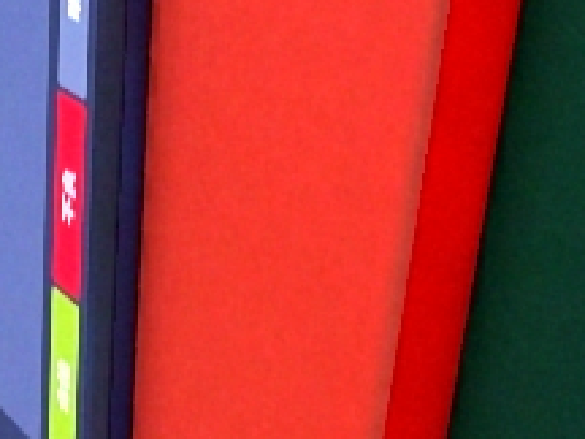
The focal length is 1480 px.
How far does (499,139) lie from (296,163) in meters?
0.050

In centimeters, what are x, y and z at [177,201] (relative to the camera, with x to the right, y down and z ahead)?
(-2.9, -0.4, 37.9)

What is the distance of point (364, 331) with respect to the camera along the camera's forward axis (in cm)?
31.4

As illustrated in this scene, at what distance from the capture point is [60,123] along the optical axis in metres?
0.411

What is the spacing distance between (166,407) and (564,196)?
0.493 ft

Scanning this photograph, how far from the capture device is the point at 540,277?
0.296m

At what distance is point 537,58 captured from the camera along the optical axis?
0.289m

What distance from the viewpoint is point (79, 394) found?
422mm

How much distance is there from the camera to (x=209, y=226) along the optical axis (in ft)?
1.199

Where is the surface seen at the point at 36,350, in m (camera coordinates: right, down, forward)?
(-0.076, 0.039, 0.446)

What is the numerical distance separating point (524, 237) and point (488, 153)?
0.061 feet

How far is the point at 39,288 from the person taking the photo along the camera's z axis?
43.8cm

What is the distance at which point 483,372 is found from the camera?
1.033 ft

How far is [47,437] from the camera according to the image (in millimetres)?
446

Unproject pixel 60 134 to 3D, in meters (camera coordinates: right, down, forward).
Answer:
(-0.064, -0.024, 0.412)
